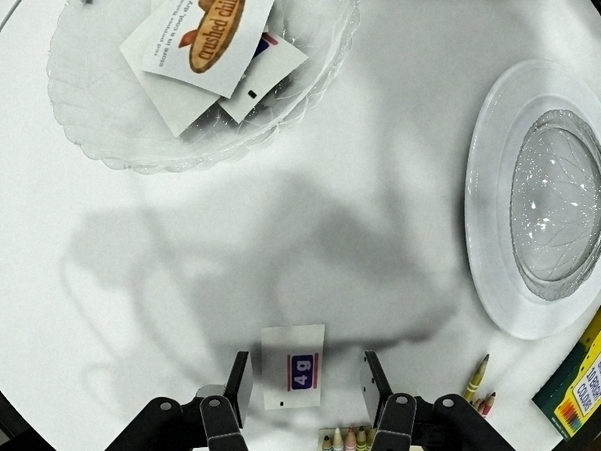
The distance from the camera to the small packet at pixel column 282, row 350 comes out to 5.7 inches.
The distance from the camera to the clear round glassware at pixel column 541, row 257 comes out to 4.8 inches.
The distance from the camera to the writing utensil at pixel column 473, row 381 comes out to 5.8 inches.
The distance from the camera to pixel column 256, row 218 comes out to 5.4 inches.
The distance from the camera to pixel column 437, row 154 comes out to 5.3 inches.
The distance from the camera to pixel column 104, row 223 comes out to 5.3 inches.
